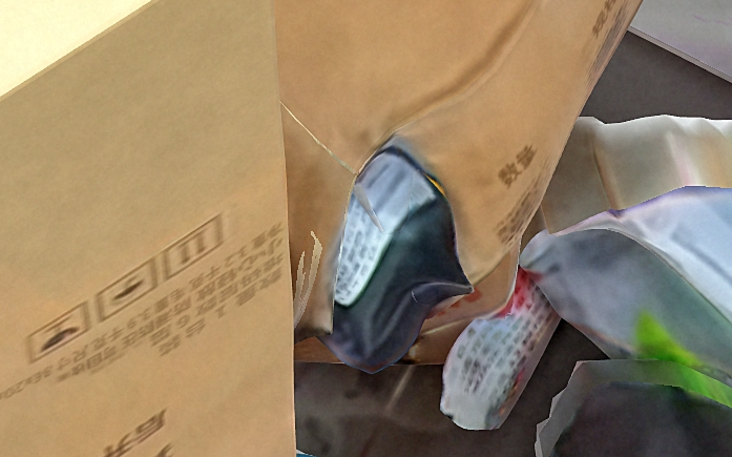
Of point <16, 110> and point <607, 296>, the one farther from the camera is point <607, 296>.
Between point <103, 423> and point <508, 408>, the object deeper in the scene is point <508, 408>.
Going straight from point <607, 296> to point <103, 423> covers 0.55 metres.
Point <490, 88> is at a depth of 2.49 metres.
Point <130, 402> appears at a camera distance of 2.32 metres.
